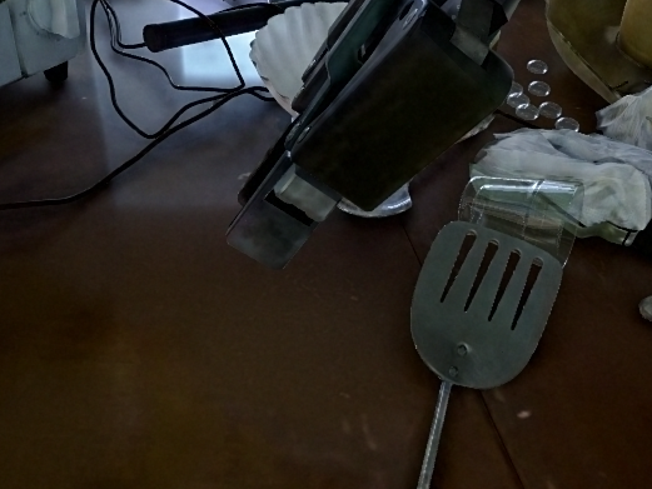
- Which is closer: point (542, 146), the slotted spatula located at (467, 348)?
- The slotted spatula located at (467, 348).
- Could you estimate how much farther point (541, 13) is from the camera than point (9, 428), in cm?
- 43.7cm farther.
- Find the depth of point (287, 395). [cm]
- Somewhere near 30.5cm.
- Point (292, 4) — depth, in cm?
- Approximately 55.5cm.
